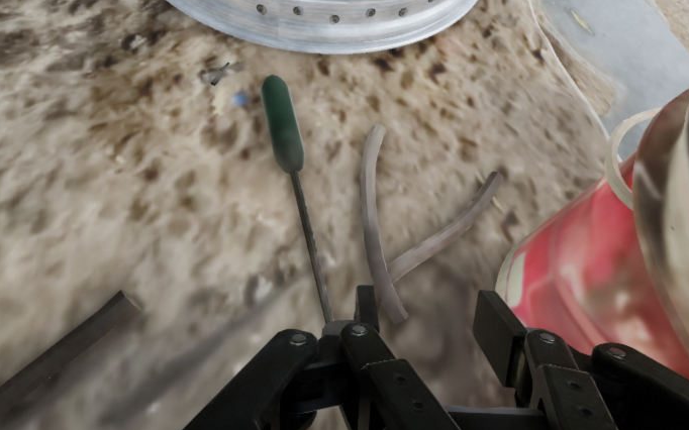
So how far away from us is the green handled screwdriver @ <273, 100> in this picture?
~12.6 inches
Give me the range from the camera to pixel <642, 388>.
~3.9 inches
Where along the depth axis is the dark metal rod @ <4, 401>, counting from the camera?
~8.5 inches
Judge whether pixel <571, 206> lies more than 6 inches away from the camera. (yes/no)
yes
Tell me the distance from the viewpoint to the silver spoked motorcycle wheel @ <237, 7>.
~14.4 inches
Find the depth of pixel <683, 397>.
~3.6 inches
